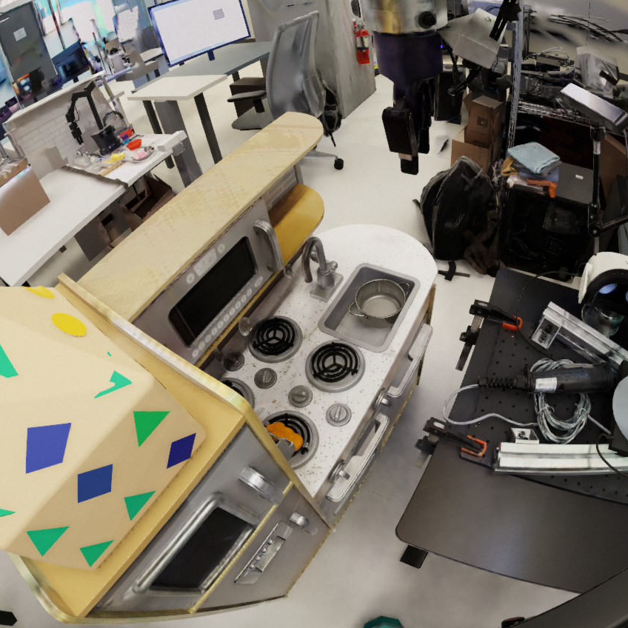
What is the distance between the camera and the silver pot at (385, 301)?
42 inches
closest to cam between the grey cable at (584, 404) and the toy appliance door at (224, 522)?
the toy appliance door
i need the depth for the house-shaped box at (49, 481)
8 inches
